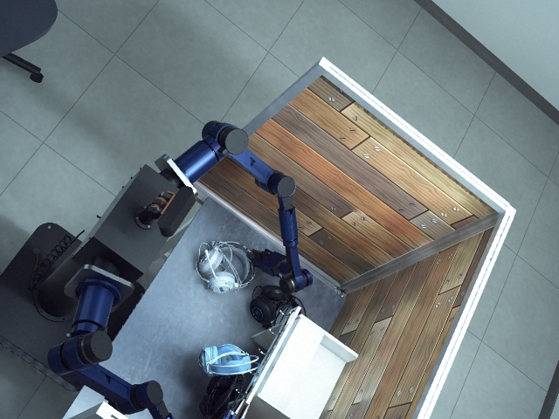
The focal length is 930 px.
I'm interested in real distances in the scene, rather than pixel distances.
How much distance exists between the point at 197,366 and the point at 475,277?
44.25 inches

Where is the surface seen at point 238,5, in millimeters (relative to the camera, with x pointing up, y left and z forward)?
(1070, 213, 4870)

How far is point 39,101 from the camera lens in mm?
4188

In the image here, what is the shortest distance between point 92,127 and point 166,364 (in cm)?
143.2

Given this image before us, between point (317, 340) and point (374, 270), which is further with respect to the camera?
point (374, 270)

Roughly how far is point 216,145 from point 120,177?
1.447 meters

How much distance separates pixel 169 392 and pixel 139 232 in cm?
80.5

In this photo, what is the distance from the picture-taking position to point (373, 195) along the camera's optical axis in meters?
3.141

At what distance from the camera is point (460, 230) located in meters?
3.034

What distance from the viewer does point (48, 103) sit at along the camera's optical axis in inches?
165.55

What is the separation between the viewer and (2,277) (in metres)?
3.483

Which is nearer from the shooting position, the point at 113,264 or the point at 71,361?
the point at 71,361

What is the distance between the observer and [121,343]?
322.3cm

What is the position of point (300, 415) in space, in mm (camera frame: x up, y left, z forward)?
(-686, -68, 3084)

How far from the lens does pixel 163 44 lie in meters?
4.583

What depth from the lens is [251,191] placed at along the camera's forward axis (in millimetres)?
3495

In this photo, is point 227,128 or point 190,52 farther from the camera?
point 190,52
